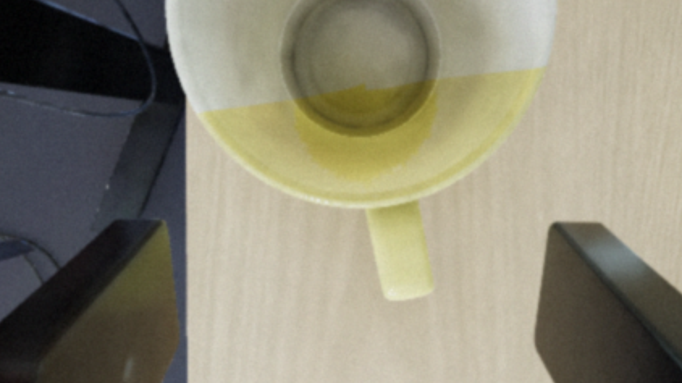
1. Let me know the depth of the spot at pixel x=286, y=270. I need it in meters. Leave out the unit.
0.257
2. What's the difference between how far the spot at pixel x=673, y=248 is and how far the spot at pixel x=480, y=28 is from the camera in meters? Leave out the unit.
0.065
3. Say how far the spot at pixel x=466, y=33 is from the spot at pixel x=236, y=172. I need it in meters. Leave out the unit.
0.117
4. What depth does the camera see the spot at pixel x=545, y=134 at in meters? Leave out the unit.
0.246
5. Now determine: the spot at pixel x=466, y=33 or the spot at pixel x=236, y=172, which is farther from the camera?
spot at pixel x=236, y=172
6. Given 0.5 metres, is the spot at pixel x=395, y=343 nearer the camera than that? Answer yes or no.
yes
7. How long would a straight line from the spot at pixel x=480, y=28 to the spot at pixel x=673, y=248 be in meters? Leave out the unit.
0.147
